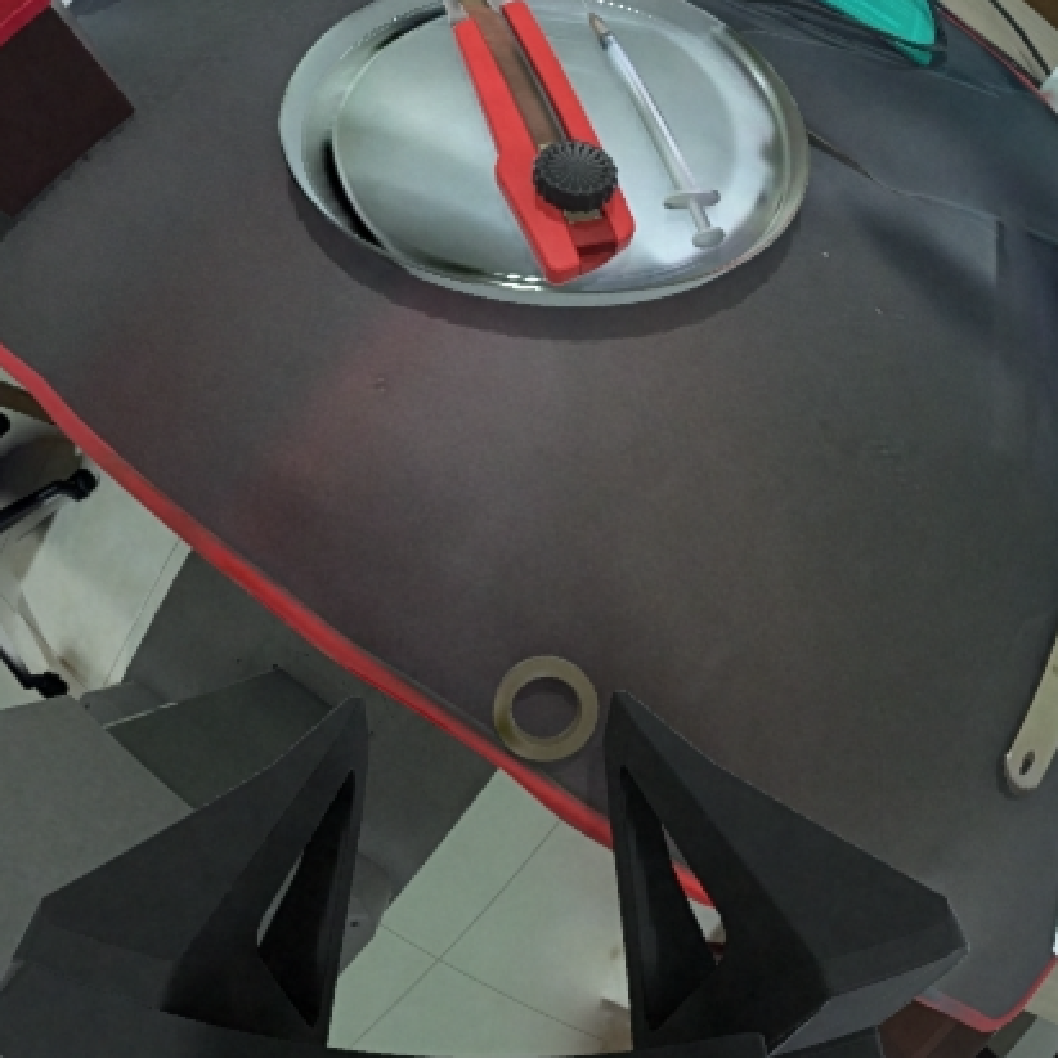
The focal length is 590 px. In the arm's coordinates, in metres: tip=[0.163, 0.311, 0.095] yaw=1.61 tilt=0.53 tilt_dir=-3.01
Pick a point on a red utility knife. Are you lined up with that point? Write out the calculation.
Red utility knife: at (562, 176)
Where the gripper would land: (490, 697)
Offset right in the picture ≈ 0.019 m
Offset up in the picture ≈ 0.126 m
Picture right, in the arm's axes = (cos(yaw), sin(yaw)) = (cos(1.61), sin(1.61)) = (-0.039, 0.999)
Picture up, in the arm's axes = (-sin(yaw), cos(yaw)) = (-0.999, -0.039)
Move = offset right × picture right + offset up × picture up = 0.019 × (-0.039, 0.999) + 0.126 × (-0.999, -0.039) = (-0.127, 0.014) m
New position = tip + move = (0.163, 0.311) + (-0.127, 0.014) = (0.036, 0.325) m
Distance to move = √((-0.127)² + 0.014²) = 0.128 m
Lined up (within 0.02 m)? 0.128 ≥ 0.02, so no
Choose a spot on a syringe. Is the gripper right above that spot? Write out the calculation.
Syringe: at (665, 142)
Where the gripper would land: (490, 697)
Offset right in the picture ≈ 0.052 m
Offset up in the picture ≈ 0.151 m
Picture right, in the arm's axes = (cos(yaw), sin(yaw)) = (cos(1.61), sin(1.61)) = (-0.039, 0.999)
Picture up, in the arm's axes = (-sin(yaw), cos(yaw)) = (-0.999, -0.039)
Move = offset right × picture right + offset up × picture up = 0.052 × (-0.039, 0.999) + 0.151 × (-0.999, -0.039) = (-0.153, 0.046) m
New position = tip + move = (0.163, 0.311) + (-0.153, 0.046) = (0.010, 0.357) m
Distance to move = √((-0.153)² + 0.046²) = 0.160 m
Lined up (within 0.02 m)? 0.160 ≥ 0.02, so no
